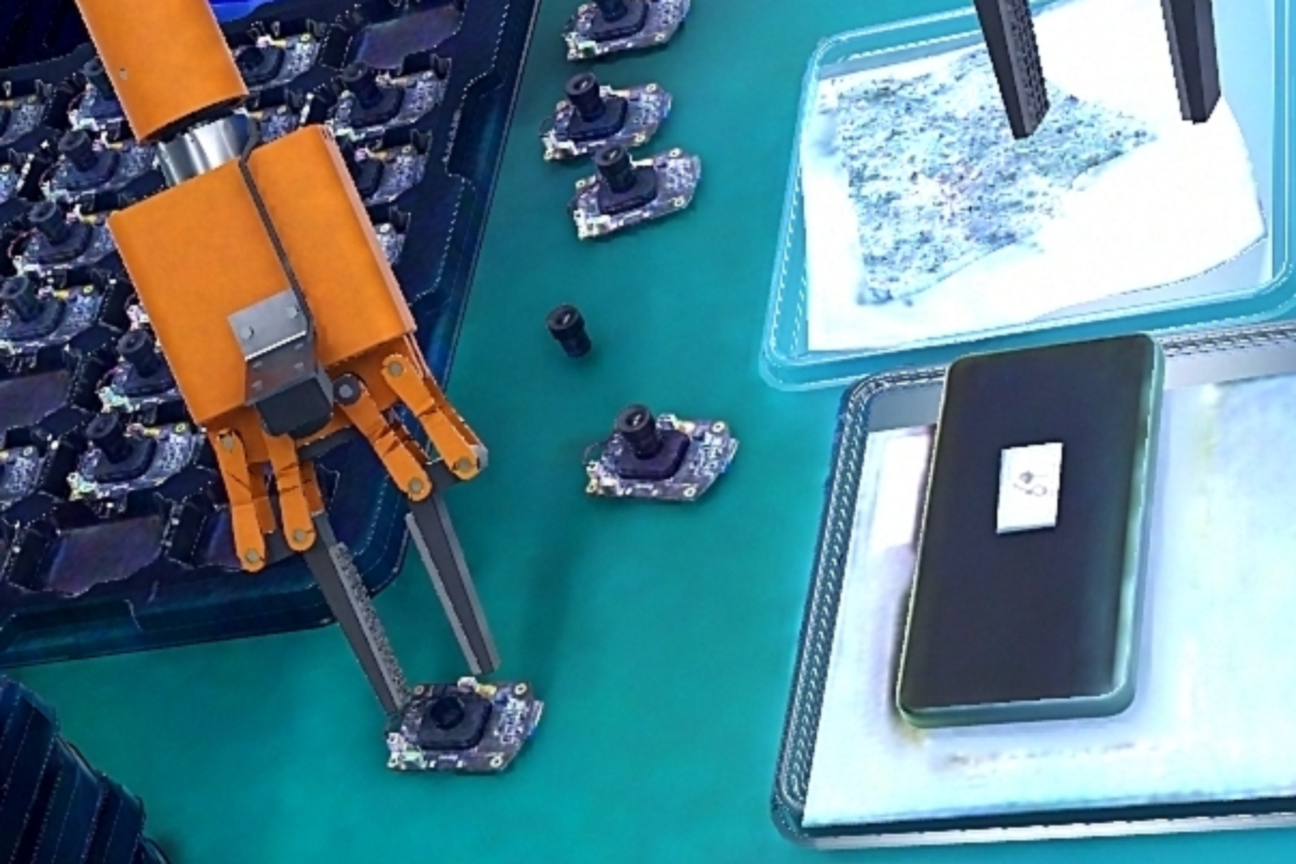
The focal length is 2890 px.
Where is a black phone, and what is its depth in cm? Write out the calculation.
Location: (1013, 663)
Endpoints: (922, 520), (1149, 541)
Size in pixels = √((1149 - 922)² + (541 - 520)²) = 228 px
Actual size ≈ 8.2 cm
Distance = focal length × actual size / size in pixels = 2890 × 8.2 / 228 = 103.9 cm
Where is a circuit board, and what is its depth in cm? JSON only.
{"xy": [445, 742], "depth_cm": 105.6}
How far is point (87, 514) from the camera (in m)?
1.226
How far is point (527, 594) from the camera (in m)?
1.103
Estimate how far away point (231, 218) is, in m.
1.024
